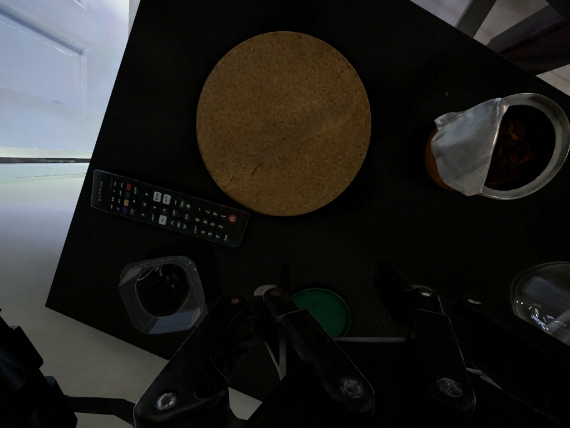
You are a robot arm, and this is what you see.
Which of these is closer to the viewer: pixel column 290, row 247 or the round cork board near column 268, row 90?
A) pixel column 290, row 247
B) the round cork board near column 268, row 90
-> B)
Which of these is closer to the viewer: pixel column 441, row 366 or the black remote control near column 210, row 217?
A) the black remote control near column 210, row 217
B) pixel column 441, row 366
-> B)
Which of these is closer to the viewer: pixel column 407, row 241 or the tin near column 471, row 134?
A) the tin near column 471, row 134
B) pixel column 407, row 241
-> A)
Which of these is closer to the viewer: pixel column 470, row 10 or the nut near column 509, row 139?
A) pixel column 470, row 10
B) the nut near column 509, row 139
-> B)
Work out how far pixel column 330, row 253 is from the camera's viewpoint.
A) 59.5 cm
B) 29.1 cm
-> B)
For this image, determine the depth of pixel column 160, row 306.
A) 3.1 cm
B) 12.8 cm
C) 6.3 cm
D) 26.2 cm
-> D)
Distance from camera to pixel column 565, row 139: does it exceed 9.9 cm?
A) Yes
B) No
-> A)
